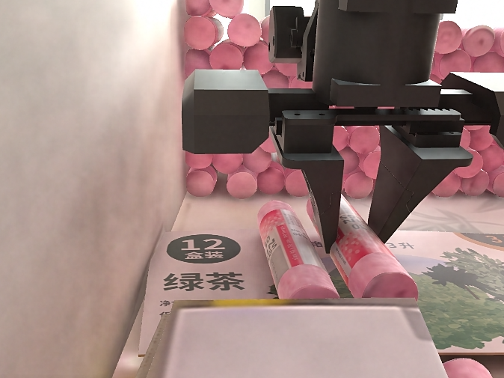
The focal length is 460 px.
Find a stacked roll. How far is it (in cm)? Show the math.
Location: (213, 28)
Endpoints: (204, 15), (204, 49)
Span in pixels = 49 - 15 = 34 px
Actual span ~ 2.7 cm
Distance = focal length * actual span / span in pixels = 460 * 2.7 / 34 = 36.5 cm
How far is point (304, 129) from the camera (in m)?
0.220
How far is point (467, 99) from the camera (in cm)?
24.0
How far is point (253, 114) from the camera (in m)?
0.204
